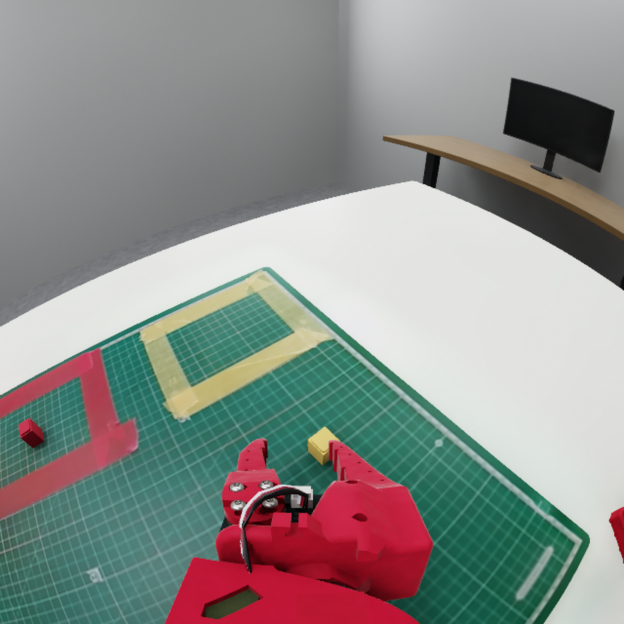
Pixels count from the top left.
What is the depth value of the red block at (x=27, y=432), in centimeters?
17.4 cm.

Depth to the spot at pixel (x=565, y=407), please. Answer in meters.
0.222 m.

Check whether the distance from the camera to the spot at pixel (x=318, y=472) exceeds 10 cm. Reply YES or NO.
YES.

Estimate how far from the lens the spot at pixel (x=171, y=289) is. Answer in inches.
14.3 in.

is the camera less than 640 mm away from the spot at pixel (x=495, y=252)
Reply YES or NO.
YES.

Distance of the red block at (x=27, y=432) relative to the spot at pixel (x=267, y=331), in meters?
0.255 m.

